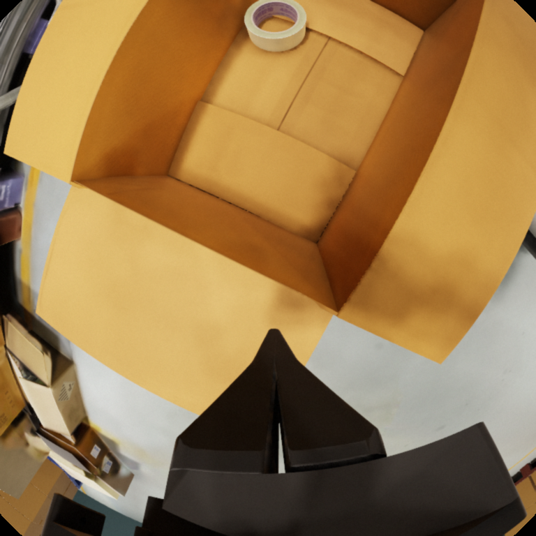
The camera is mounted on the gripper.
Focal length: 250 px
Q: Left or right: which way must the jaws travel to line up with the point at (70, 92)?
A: Left
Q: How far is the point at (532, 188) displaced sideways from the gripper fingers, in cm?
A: Right: 29.0 centimeters
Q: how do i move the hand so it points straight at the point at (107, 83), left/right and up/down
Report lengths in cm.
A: Left: 16.9 centimeters, up: 17.6 centimeters
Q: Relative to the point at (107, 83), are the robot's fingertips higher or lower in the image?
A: Lower
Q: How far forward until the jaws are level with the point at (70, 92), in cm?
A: 14.6 centimeters
